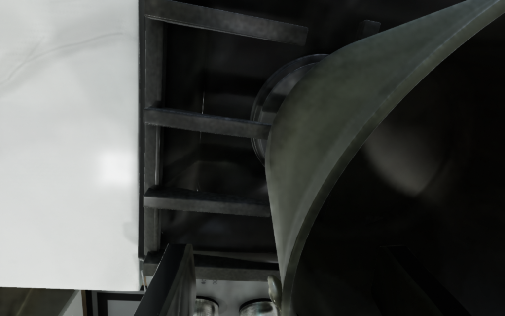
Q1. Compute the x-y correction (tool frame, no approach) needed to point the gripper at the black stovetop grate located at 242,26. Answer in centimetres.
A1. left by 1.6, up by 8.6

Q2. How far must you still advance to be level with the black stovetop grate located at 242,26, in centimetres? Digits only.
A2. 8.8

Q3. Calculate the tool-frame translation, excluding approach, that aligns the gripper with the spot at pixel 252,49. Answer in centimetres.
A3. left by 1.1, up by 7.9

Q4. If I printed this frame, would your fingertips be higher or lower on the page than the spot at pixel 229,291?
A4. higher

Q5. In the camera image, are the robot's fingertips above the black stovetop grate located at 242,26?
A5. no

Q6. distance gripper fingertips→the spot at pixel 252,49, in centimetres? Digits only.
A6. 16.4

